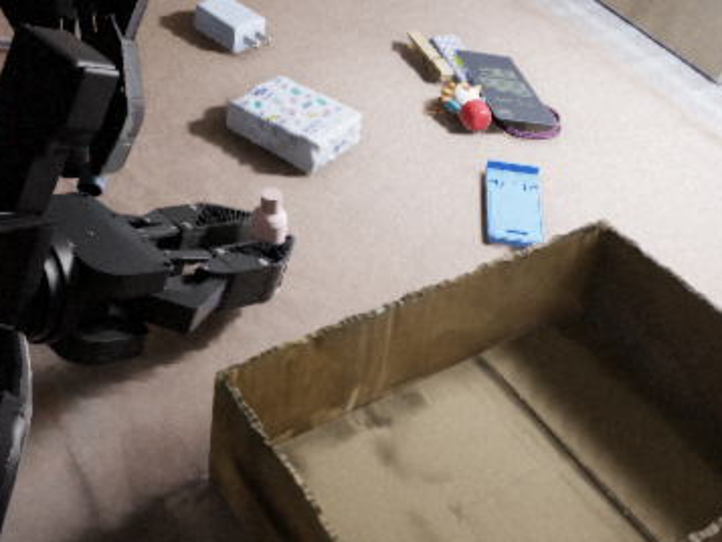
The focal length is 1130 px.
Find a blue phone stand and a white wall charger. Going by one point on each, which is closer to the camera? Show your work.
Blue phone stand: at (524, 209), depth ≈ 75.3 cm
White wall charger: at (237, 35), depth ≈ 87.8 cm
Comparison: 75.3 < 87.8
Answer: blue phone stand
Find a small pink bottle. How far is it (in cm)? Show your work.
Pixel: (267, 213)
Edge pixels: (266, 242), (273, 188)
Apparent size = sqrt((273 - 266)^2 + (242 - 188)^2) = 54 px
Real size ≈ 3.1 cm
Distance from the camera = focal length * real size / apparent size = 1130 * 3.1 / 54 = 64.9 cm
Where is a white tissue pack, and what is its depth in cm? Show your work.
Pixel: (316, 140)
Edge pixels: (242, 97), (347, 149)
Apparent size = sqrt((347 - 242)^2 + (149 - 97)^2) = 117 px
Real size ≈ 8.2 cm
Distance from the camera = focal length * real size / apparent size = 1130 * 8.2 / 117 = 79.2 cm
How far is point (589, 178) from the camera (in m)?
0.80
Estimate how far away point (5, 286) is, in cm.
51.4
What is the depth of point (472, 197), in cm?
76.8
